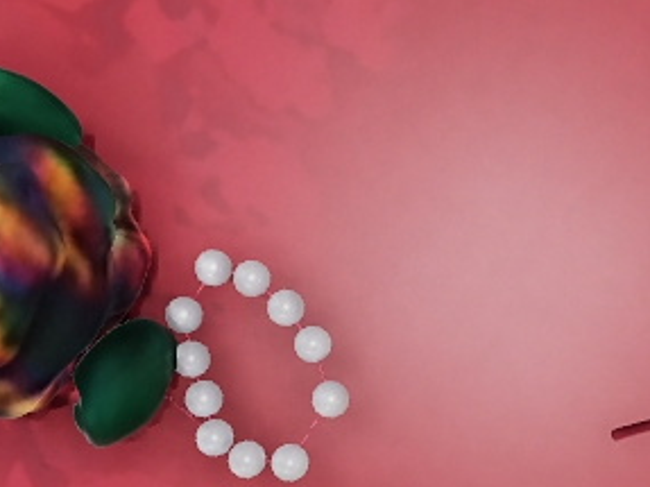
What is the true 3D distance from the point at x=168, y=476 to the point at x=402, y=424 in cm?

4.5 centimeters.

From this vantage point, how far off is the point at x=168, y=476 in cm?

21.4 centimeters.

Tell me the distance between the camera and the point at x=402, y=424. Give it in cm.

21.1 centimeters.

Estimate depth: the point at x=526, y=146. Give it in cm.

21.3 centimeters.

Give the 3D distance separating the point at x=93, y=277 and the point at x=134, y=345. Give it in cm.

1.4 centimeters.

